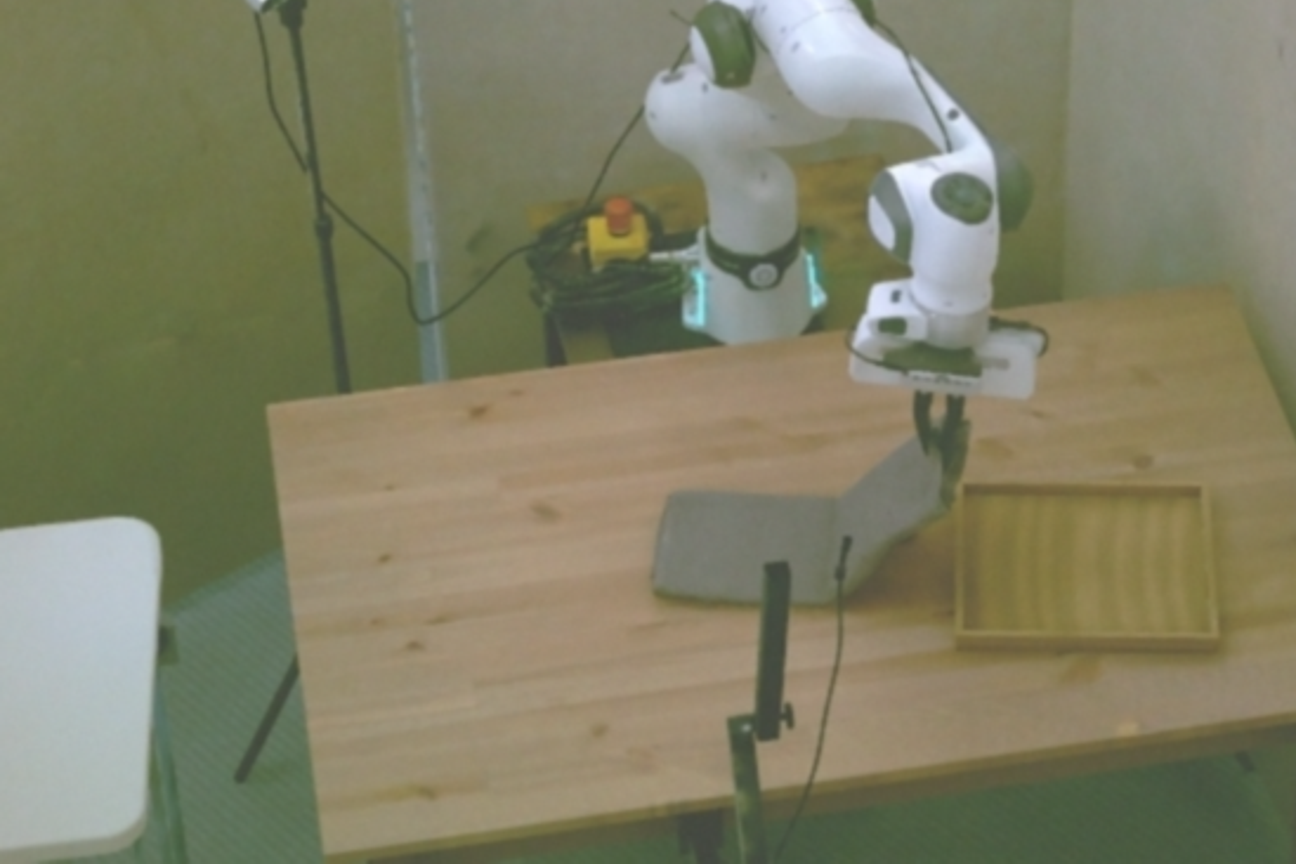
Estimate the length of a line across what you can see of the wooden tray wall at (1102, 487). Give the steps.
Real size ~ 27.4 cm
Edges: (963, 486), (1201, 489)
Size in the image = sqrt((1201 - 963)**2 + (489 - 486)**2) = 238 px
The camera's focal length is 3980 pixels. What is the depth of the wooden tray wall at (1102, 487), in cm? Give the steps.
Distance = focal length * real size / size in the image = 3980 * 27.4 / 238 = 458.2 cm
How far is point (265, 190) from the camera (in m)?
5.21
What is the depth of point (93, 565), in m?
4.48
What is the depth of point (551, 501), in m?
4.59
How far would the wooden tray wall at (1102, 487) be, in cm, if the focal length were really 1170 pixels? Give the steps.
Distance = focal length * real size / size in the image = 1170 * 27.4 / 238 = 134.7 cm
